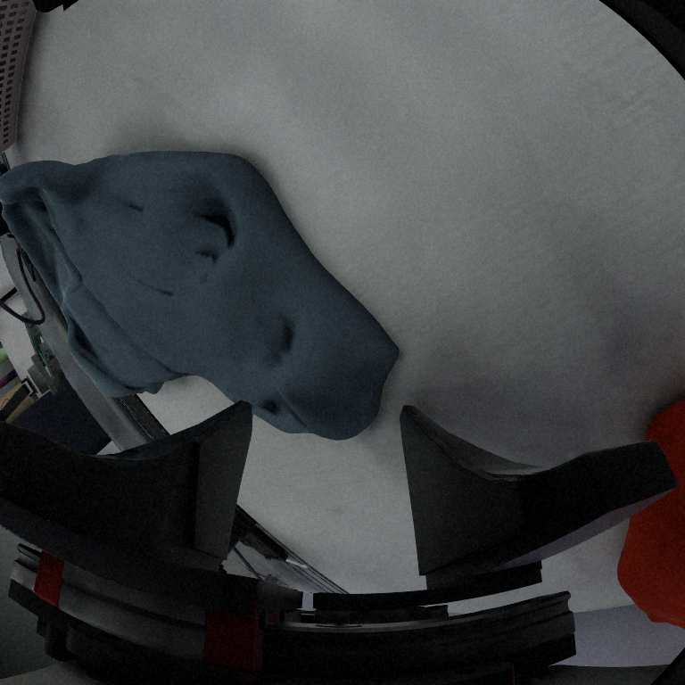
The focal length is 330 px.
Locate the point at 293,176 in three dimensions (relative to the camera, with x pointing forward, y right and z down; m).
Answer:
(0.123, -0.020, -0.067)

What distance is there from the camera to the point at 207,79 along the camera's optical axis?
0.366 ft

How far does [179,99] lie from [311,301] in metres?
0.127

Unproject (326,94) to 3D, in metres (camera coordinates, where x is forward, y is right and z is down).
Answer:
(0.098, -0.006, -0.090)

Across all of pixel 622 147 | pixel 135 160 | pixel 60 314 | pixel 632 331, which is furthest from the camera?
pixel 60 314

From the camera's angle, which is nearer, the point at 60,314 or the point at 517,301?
the point at 517,301

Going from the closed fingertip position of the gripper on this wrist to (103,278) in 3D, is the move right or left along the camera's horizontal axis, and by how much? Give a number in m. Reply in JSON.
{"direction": "left", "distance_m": 0.128}

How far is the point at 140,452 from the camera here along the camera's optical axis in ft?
0.244

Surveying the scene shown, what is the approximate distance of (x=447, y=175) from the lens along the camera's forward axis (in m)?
0.097

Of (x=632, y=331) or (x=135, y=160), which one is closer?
(x=632, y=331)

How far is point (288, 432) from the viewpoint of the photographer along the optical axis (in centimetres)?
18.6

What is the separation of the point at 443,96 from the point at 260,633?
0.130 metres

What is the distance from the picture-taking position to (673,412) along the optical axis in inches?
3.16

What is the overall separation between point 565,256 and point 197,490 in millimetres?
138

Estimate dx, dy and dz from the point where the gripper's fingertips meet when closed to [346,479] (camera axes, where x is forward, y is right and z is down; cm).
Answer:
(7.9, 1.1, 7.1)

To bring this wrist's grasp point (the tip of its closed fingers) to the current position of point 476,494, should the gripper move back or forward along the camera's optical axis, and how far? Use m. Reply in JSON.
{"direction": "back", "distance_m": 0.079}

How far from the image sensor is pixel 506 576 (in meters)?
0.063

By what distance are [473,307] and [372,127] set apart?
2.93 inches

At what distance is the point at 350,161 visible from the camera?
11.0 centimetres

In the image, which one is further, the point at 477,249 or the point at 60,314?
the point at 60,314

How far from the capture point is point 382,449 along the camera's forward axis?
0.185 metres

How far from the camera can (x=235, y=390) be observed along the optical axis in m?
0.192

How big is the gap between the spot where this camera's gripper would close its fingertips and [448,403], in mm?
56

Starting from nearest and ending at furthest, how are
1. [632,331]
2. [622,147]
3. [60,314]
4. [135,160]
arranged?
[622,147] < [632,331] < [135,160] < [60,314]

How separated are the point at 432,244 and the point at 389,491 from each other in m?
0.163

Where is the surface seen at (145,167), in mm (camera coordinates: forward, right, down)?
(118, -89, -79)
